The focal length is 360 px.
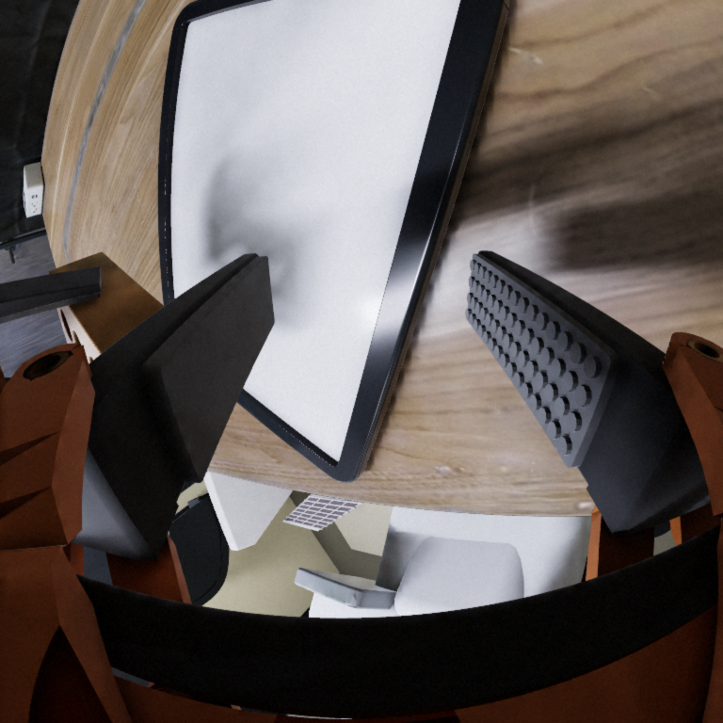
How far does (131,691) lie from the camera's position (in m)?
0.009

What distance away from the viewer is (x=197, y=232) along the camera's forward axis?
0.701ft

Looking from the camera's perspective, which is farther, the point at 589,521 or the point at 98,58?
the point at 589,521

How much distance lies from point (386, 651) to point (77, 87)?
1.978 ft

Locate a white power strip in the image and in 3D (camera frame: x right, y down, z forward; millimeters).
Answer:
(33,182), at (-727, -398, 483)

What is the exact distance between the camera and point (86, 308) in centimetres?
12.7

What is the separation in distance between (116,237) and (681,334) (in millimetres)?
447

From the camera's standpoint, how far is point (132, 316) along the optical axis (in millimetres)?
129

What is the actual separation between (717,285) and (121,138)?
1.410 feet

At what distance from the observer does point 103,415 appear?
0.099 ft

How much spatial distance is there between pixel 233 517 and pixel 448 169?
167.1 centimetres

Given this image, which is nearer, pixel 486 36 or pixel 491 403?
pixel 486 36

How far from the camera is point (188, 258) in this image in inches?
9.11

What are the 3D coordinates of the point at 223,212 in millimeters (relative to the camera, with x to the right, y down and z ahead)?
(-82, -89, 190)

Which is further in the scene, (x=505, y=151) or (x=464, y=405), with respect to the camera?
(x=464, y=405)

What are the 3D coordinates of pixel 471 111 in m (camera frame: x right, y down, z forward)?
(0.036, -0.082, 0.094)

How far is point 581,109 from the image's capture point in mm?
82

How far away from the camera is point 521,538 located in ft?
1.246
